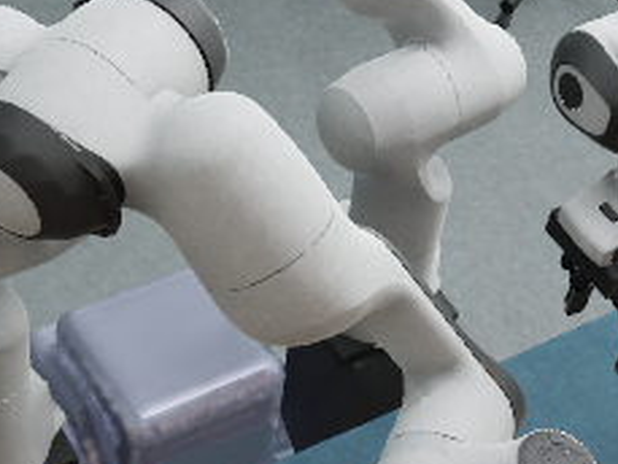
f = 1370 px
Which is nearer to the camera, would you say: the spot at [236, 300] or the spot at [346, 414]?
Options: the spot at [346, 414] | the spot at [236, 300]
the spot at [236, 300]
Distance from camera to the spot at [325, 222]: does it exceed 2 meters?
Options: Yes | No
No
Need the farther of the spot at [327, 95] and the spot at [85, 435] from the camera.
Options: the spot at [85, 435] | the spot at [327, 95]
the spot at [85, 435]
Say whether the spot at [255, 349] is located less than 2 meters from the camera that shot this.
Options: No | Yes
Yes
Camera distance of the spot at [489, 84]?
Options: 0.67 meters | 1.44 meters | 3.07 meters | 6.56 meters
1.44 meters
